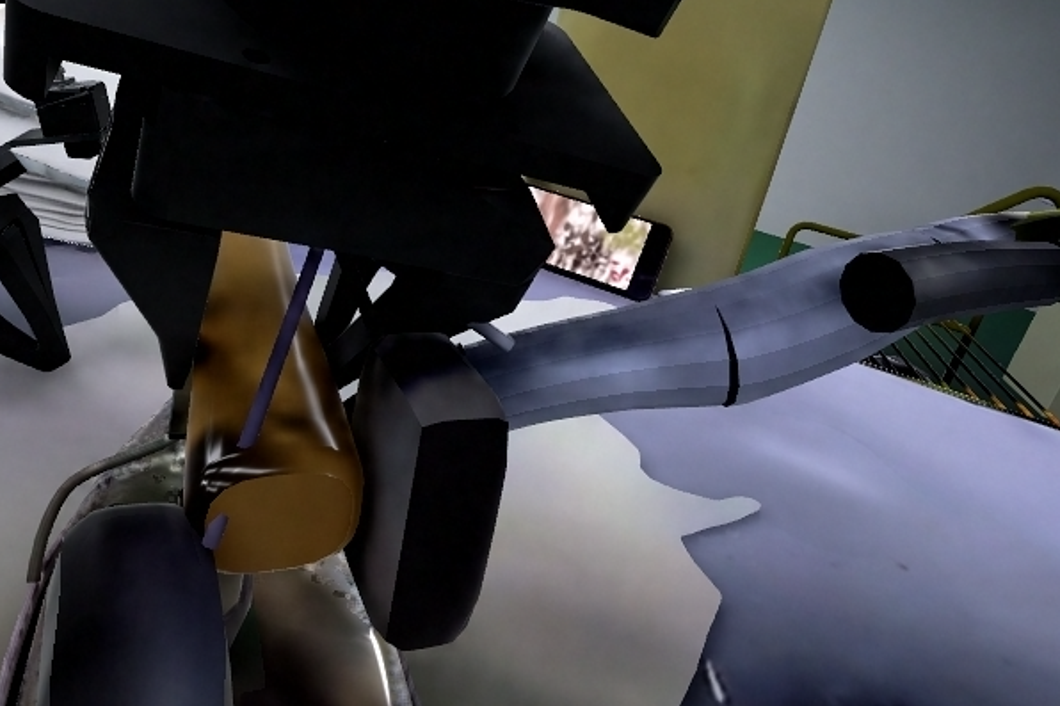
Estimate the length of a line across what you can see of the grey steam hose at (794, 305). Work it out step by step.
Actual size ≈ 3.0 cm
Opposite edges: (782, 259), (814, 379)
Size in pixels = √((814 − 782)² + (379 − 259)²) = 124 px
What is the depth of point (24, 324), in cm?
41.3
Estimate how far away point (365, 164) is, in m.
0.111
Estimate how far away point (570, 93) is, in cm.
13.6
